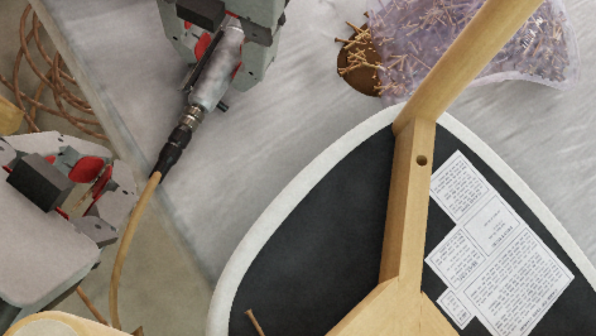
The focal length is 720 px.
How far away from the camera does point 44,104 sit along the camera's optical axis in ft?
5.126

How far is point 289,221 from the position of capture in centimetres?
76.4

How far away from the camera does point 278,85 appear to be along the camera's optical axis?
872 millimetres

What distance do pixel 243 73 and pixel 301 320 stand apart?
27.2 centimetres

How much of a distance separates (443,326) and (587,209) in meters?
0.332

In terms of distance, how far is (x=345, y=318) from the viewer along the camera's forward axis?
2.384 feet

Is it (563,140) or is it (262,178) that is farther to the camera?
(563,140)

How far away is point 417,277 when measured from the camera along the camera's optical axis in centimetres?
71.5

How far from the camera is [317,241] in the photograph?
765mm

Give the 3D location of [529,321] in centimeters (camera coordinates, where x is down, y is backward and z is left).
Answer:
(17.1, -79.6, -25.8)

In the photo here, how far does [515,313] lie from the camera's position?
0.794 metres

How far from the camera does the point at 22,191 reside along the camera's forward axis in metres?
0.559

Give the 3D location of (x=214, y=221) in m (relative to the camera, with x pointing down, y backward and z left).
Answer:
(0.059, -0.802, 0.092)

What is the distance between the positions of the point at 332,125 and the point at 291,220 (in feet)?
0.521

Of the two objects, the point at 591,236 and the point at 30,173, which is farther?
the point at 591,236

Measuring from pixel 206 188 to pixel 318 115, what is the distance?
0.165 metres

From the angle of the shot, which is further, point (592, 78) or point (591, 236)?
point (592, 78)
